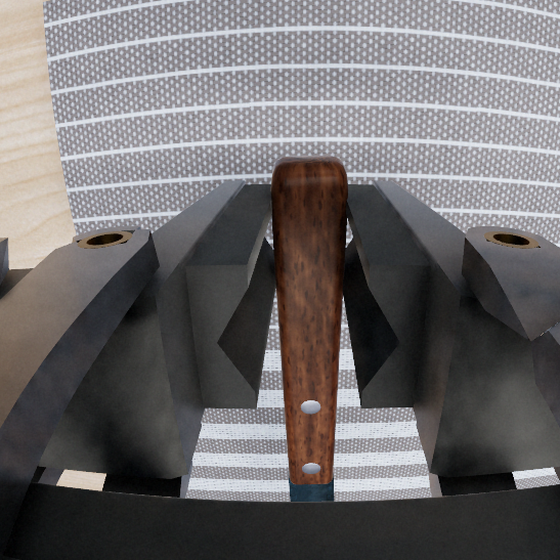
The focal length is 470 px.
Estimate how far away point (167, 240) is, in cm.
6.1
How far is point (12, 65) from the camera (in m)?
0.130
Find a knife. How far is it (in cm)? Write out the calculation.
Location: (307, 320)
Endpoints: (278, 328), (340, 328)
Size in the image = 340 − 278 = 62 px
True size ≈ 1.4 cm
Depth = focal length × true size / size in the image = 470 × 1.4 / 62 = 10.6 cm
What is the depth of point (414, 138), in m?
0.151
